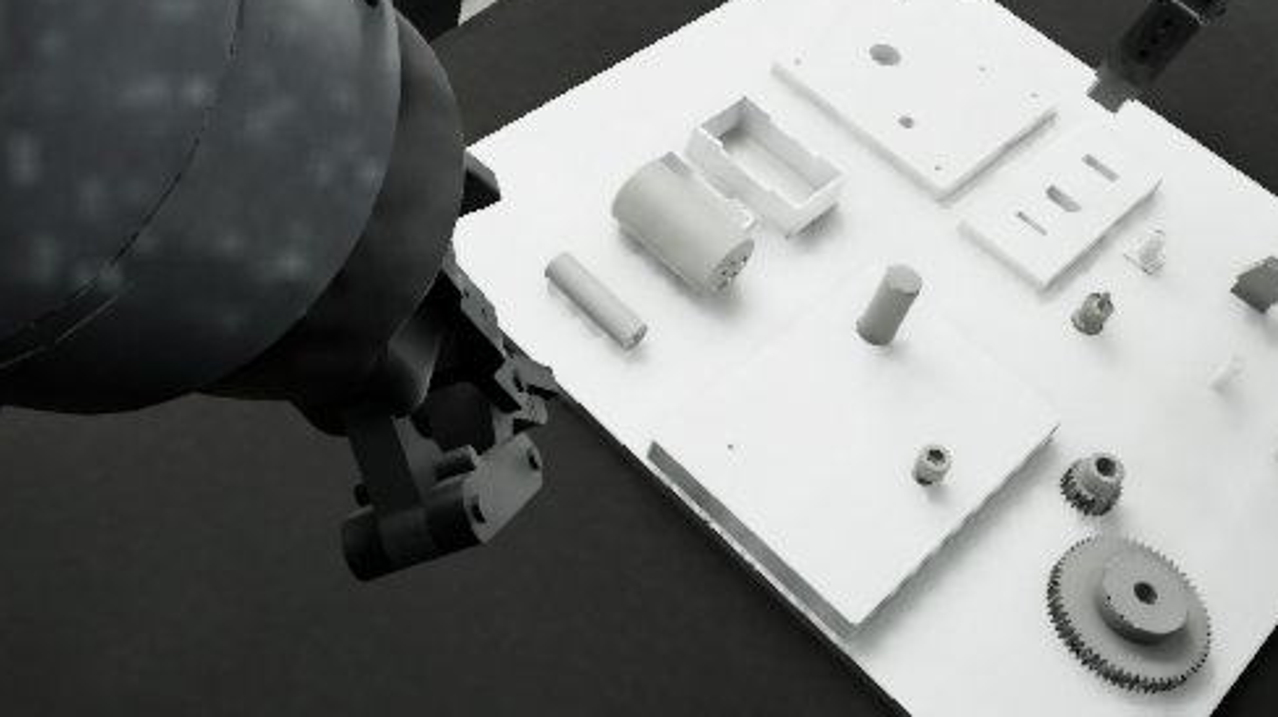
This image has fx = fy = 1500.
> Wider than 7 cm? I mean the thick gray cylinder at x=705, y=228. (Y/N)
N
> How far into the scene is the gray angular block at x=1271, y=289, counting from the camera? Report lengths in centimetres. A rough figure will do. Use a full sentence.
The camera's distance to the gray angular block at x=1271, y=289 comes out to 70 cm.
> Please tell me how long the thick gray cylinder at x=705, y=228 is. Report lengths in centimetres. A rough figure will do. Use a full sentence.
Tip to tip, the thick gray cylinder at x=705, y=228 measures about 6 cm.
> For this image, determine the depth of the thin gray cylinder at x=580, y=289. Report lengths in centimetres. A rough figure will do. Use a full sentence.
In camera coordinates, the thin gray cylinder at x=580, y=289 has a depth of 63 cm.
